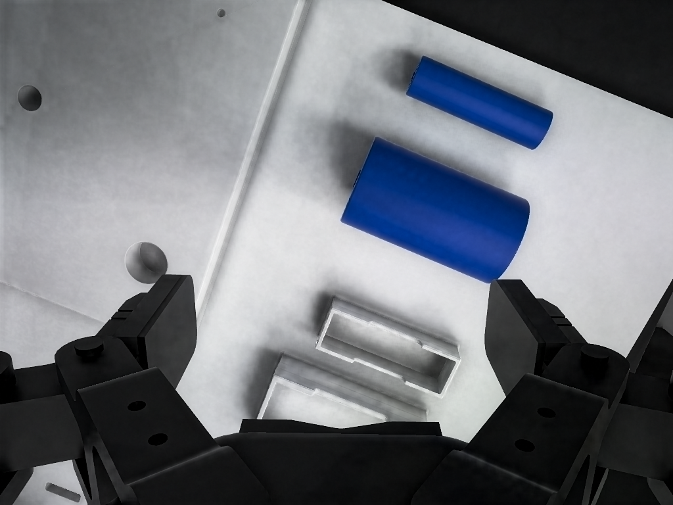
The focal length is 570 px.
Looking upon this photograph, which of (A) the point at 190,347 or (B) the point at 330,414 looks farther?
(B) the point at 330,414

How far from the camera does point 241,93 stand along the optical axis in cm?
20.2

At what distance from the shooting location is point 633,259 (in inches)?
8.58

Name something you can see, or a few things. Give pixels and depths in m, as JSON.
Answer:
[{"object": "blue thick cylinder", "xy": [397, 189], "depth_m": 0.187}, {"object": "blue thin cylinder", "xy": [439, 89], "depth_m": 0.195}]

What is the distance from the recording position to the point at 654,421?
10.0 cm

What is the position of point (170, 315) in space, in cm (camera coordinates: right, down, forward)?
(-3.8, 1.4, 13.0)

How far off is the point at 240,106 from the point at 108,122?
50mm

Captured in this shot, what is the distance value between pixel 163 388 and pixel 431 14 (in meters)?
0.174

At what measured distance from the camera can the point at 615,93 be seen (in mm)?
209

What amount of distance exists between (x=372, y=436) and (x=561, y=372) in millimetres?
38

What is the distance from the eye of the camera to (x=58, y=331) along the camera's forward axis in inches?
9.79

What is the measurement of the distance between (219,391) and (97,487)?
0.541ft

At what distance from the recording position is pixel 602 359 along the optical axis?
103mm

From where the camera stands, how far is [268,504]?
61mm

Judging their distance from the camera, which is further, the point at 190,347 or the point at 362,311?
the point at 362,311

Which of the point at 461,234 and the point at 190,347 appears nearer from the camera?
the point at 190,347

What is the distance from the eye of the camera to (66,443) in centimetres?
10.4

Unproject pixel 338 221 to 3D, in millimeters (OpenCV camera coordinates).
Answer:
(1, -12, 225)
